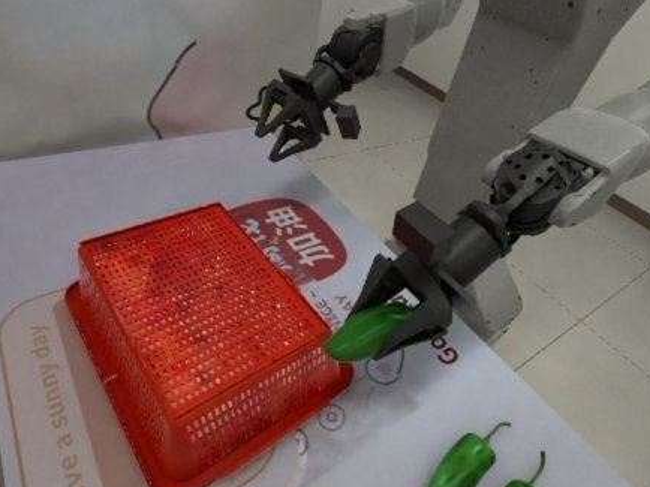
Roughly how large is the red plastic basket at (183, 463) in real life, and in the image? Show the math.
True span ≈ 32.3 cm
Edges: (148, 221), (263, 451)
Span in the image = √((263 − 148)² + (451 − 221)²) = 257 px
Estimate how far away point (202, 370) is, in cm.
36.9
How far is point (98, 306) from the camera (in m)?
0.442
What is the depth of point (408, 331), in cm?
33.4
